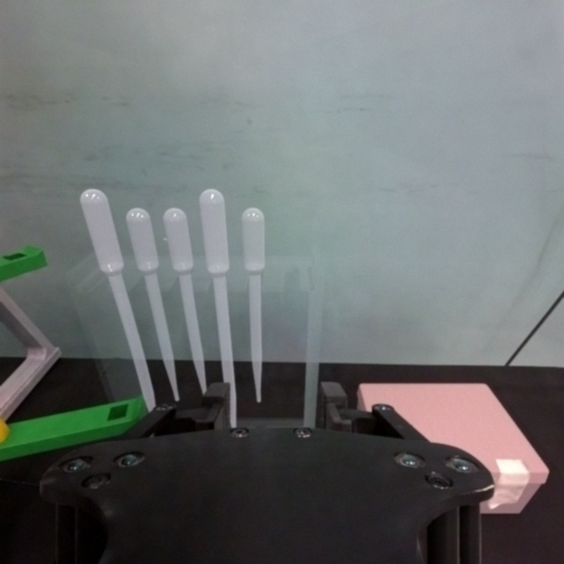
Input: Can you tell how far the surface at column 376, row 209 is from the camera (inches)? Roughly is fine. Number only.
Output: 24
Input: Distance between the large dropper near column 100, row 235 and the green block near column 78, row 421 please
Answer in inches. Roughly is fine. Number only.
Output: 4
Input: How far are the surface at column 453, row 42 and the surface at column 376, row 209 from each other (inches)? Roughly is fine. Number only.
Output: 10
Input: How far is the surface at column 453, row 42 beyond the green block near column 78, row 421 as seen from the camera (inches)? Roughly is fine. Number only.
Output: 13
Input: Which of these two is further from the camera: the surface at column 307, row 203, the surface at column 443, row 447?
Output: surface at column 307, row 203
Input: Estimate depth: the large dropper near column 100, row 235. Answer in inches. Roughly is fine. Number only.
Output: 8
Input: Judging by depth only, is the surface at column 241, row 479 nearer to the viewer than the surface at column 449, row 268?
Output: Yes.
